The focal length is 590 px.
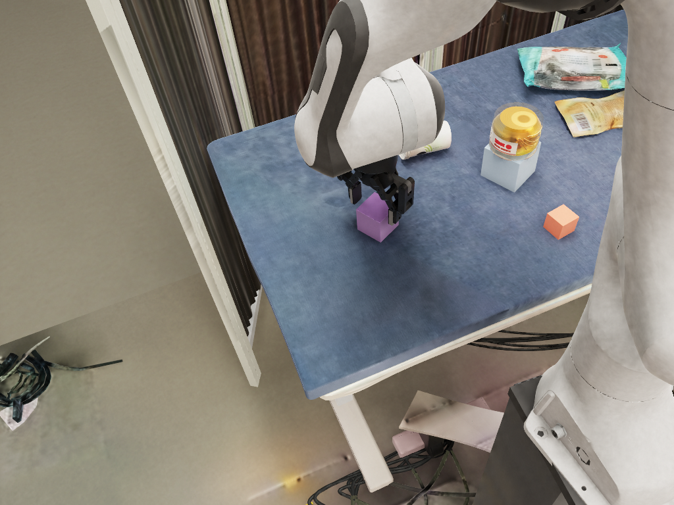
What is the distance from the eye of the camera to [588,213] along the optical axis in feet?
3.297

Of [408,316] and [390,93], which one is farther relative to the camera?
[408,316]

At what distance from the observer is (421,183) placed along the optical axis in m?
1.078

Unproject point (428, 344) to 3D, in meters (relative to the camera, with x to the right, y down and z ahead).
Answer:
(0.136, 0.136, 0.881)

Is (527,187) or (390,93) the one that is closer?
(390,93)

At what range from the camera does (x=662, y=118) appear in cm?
37.7

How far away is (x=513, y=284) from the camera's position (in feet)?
3.043

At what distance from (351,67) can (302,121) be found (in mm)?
144

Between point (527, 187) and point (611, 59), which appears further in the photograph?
point (611, 59)

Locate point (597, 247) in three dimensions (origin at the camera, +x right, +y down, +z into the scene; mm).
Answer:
(420, -8, 959)

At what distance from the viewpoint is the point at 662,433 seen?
2.159 ft

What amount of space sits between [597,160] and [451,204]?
0.289 m

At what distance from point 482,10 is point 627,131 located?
16.1 centimetres

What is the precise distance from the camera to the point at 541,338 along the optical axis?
1657 millimetres

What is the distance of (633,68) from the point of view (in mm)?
382

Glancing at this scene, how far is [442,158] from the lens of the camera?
1115 mm

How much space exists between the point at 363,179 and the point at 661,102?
580 millimetres

